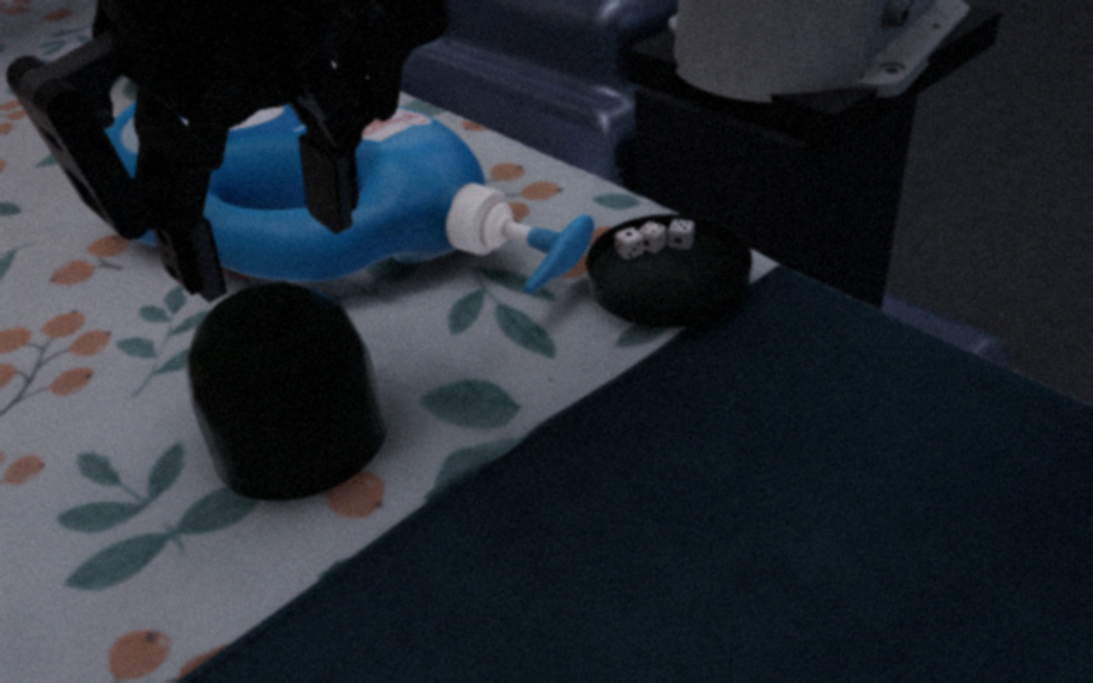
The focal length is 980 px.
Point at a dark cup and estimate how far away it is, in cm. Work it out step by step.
Pixel: (280, 417)
Edge pixels: (249, 286), (318, 493)
Apparent span = sqrt((318 - 249)^2 + (493 - 286)^2) = 218 px
Actual span: about 9.0 cm
Distance = focal length * actual span / apparent span = 980 * 9.0 / 218 = 40.5 cm
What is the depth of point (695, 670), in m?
0.33
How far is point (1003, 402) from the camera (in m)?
0.42
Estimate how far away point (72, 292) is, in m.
0.55
